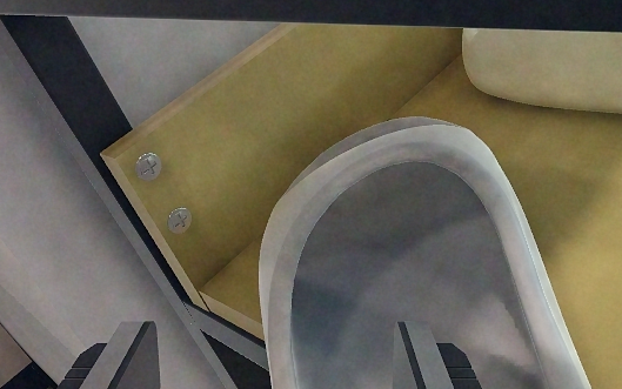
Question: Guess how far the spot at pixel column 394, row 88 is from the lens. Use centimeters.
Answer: 39.5 centimeters

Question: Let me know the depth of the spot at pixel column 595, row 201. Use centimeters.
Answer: 28.2 centimeters

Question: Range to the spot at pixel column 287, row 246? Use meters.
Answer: 0.219 meters

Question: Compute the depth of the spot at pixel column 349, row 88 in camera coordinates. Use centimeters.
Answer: 37.1 centimeters

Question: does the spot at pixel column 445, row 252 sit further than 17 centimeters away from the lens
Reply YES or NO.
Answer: YES

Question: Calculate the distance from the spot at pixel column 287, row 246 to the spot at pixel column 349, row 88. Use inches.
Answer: 6.7 inches

